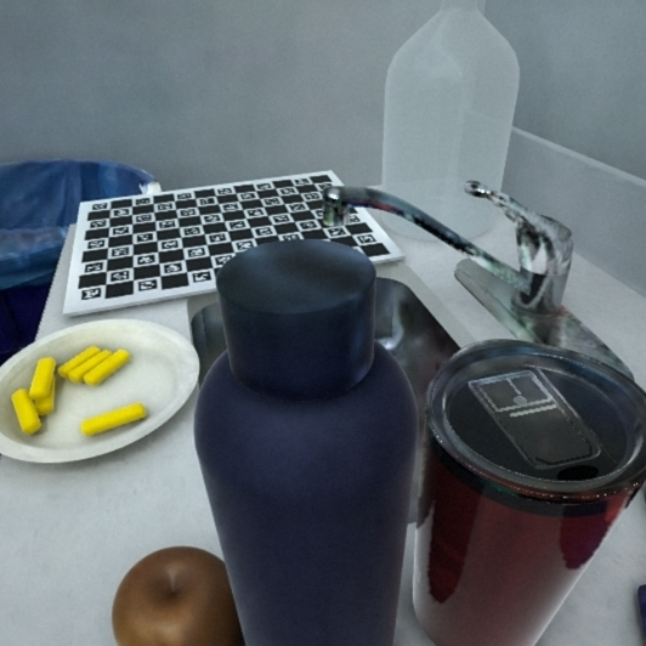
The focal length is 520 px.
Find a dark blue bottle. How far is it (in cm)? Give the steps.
Location: (321, 604)
Edge pixels: (219, 543), (406, 529)
Apparent span = sqrt((406 - 219)**2 + (543 - 529)**2) = 188 px
Real span ~ 6.4 cm
Depth = focal length * real span / apparent span = 520 * 6.4 / 188 = 17.7 cm
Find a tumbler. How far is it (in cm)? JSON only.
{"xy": [502, 551], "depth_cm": 19.8}
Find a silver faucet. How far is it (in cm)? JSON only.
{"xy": [534, 294], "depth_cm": 48.4}
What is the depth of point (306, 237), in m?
0.675
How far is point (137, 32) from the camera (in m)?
1.137
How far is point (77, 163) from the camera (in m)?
1.174
